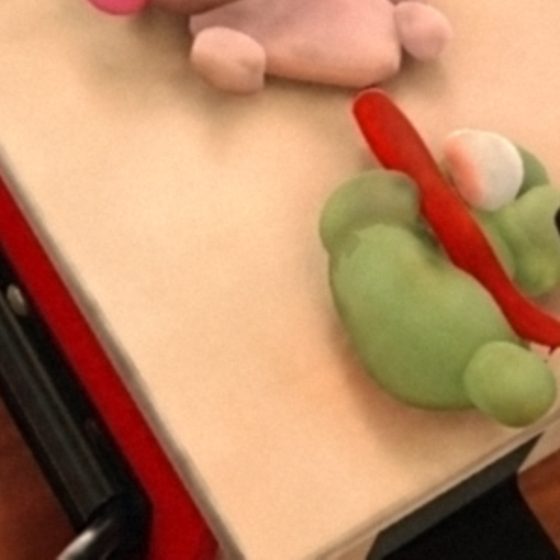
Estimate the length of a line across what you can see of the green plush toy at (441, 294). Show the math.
True size ≈ 5.8 cm
Edge pixels: (411, 406), (485, 132)
Size in the image = √((485 - 411)² + (406 - 132)²) = 284 px
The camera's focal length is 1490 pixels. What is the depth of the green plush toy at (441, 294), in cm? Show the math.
Depth = focal length × true size / size in the image = 1490 × 5.8 / 284 = 30.4 cm
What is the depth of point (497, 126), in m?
0.342
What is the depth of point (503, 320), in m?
0.287
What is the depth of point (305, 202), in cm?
32.2
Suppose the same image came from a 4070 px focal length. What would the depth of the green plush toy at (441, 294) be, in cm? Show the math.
Depth = focal length × true size / size in the image = 4070 × 5.8 / 284 = 83.1 cm
